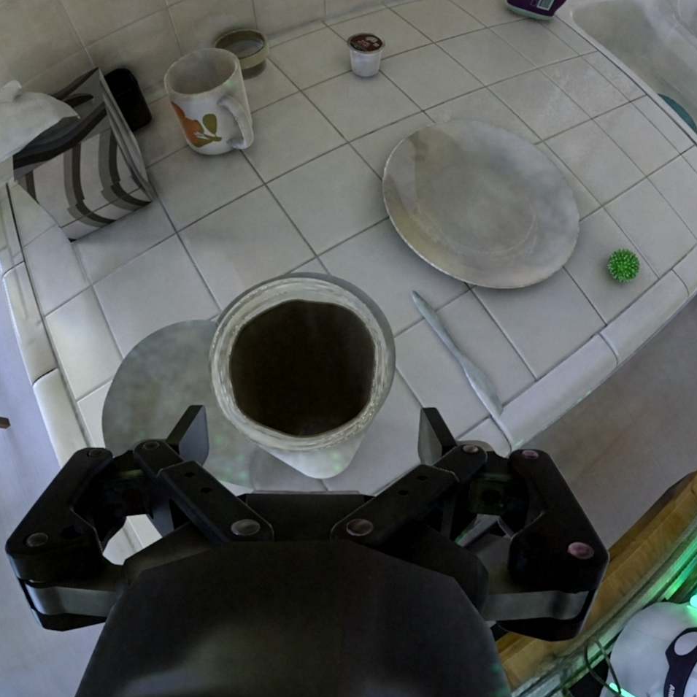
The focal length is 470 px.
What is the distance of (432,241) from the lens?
1.522 feet

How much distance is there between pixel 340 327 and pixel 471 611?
0.123m

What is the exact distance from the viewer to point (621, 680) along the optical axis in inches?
16.20

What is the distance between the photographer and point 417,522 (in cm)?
10.7

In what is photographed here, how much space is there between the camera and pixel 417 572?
0.065 m

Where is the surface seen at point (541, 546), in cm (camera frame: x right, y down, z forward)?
(4.5, 4.6, 9.8)

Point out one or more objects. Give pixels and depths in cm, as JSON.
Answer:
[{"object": "white paper roll", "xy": [266, 364], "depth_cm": 20.2}, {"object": "large plate", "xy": [514, 220], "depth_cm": 48.2}, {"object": "white mug", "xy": [217, 108], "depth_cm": 43.7}, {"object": "striped box", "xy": [107, 163], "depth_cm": 39.8}, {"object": "white curved dome", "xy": [13, 122], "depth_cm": 33.7}]

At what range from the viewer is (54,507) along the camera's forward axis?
9.9 centimetres

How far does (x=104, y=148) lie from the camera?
380mm

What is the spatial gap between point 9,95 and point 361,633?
1.747 feet

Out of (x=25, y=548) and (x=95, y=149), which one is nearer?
(x=25, y=548)

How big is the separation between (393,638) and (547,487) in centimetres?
8.4

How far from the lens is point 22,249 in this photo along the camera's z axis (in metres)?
0.468

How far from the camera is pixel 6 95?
1.115 ft

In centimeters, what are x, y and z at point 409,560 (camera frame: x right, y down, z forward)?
(1.3, 4.6, 9.5)

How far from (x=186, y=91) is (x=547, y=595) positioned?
56.8 cm

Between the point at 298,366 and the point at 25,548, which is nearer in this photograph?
the point at 25,548
